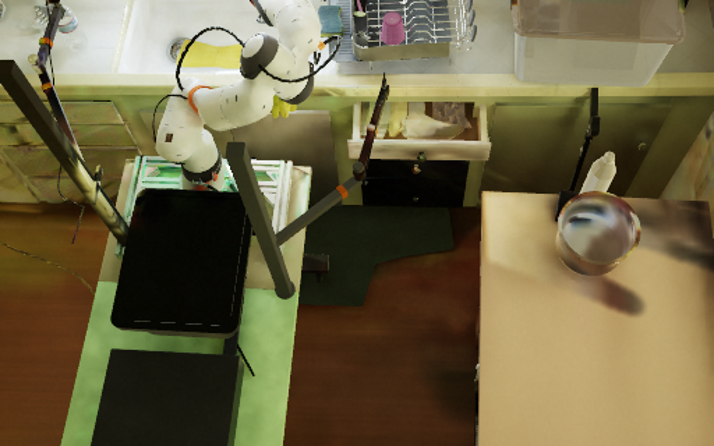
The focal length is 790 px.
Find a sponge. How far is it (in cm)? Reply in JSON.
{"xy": [328, 11], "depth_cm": 258.1}
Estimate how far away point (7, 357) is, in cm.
315.0
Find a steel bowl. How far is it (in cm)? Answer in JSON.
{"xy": [594, 244], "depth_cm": 222.5}
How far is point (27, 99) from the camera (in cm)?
172.2
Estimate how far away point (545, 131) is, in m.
2.69
